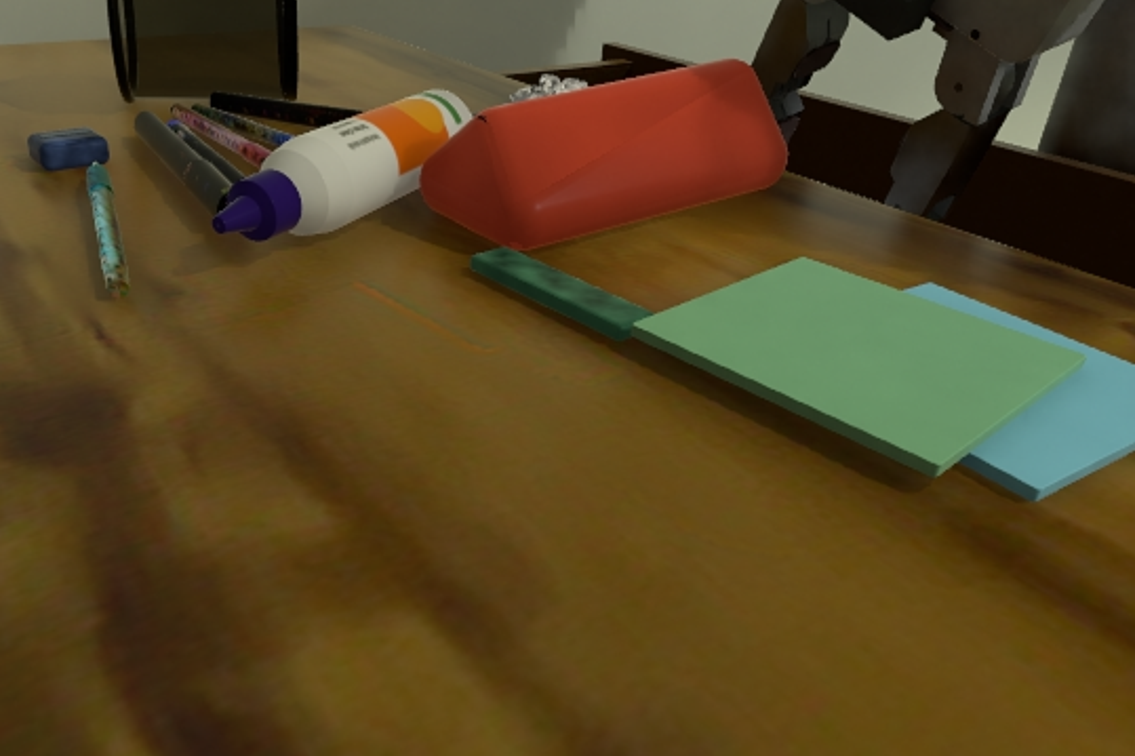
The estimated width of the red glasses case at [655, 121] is 5.8 cm.
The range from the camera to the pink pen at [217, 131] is 46.0 cm.
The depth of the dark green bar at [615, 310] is 30.0 cm.
